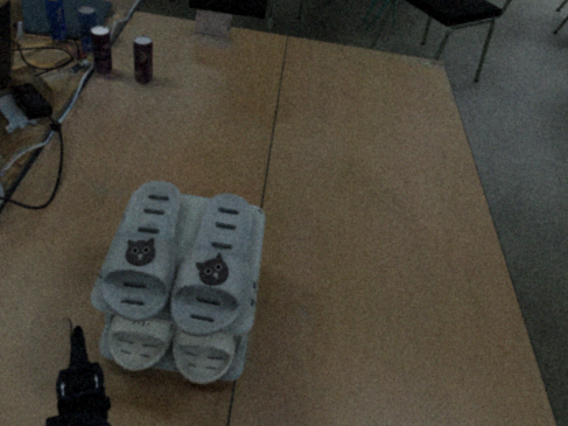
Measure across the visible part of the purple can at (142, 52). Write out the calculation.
True size ≈ 13.8 cm
Edge pixels: (142, 35), (142, 84)
Apparent size = 84 - 35 = 49 px
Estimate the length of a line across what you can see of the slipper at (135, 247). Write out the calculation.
True size ≈ 9.8 cm
Edge pixels: (113, 242), (174, 257)
Apparent size = √((174 - 113)² + (257 - 242)²) = 63 px
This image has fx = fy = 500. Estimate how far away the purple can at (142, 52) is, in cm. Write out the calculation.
Distance from the camera = focal length × true size / apparent size = 500 × 13.8 / 49 = 140.8 cm
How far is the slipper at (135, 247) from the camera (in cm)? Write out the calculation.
Distance from the camera = focal length × true size / apparent size = 500 × 9.8 / 63 = 77.8 cm
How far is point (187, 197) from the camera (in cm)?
92.2
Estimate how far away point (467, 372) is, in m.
0.890
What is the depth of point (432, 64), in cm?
170.0
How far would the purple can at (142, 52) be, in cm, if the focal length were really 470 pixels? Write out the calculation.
Distance from the camera = focal length × true size / apparent size = 470 × 13.8 / 49 = 132.4 cm
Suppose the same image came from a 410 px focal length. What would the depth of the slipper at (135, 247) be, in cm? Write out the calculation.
Distance from the camera = focal length × true size / apparent size = 410 × 9.8 / 63 = 63.8 cm
